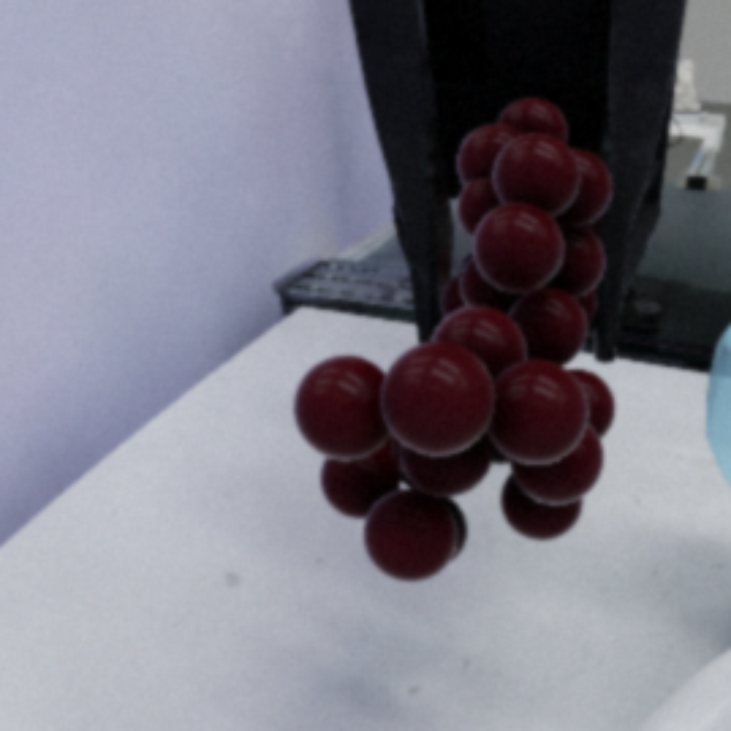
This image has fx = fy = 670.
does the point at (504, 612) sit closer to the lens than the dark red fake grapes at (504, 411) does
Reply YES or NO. NO
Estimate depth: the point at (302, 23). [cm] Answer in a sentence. Seen from the camera, the point at (302, 23) lies at a depth of 69.0 cm.
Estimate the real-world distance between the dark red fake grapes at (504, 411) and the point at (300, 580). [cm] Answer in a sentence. A string stretched from the dark red fake grapes at (504, 411) to the point at (300, 580) would measure 28.1 cm.
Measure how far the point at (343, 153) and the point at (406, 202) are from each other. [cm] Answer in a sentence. The straight-line distance between the point at (343, 153) and the point at (406, 202) is 65.5 cm.
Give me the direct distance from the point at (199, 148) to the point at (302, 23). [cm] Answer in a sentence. The point at (199, 148) and the point at (302, 23) are 21.2 cm apart.
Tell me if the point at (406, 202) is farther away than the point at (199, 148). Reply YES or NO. NO
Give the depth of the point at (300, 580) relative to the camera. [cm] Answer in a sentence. The depth of the point at (300, 580) is 36.8 cm.
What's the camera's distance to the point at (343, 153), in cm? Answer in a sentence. Along the camera's viewing axis, the point at (343, 153) is 81.3 cm out.
